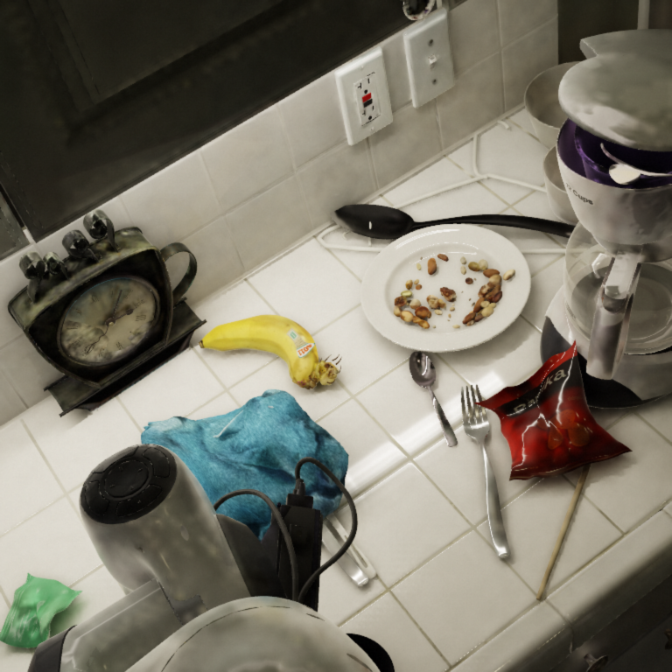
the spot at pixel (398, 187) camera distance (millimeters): 1445
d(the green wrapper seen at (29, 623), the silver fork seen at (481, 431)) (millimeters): 527
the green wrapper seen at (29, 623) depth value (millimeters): 1110
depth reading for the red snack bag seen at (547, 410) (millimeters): 1130
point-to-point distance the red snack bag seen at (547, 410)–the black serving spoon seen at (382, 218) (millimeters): 401
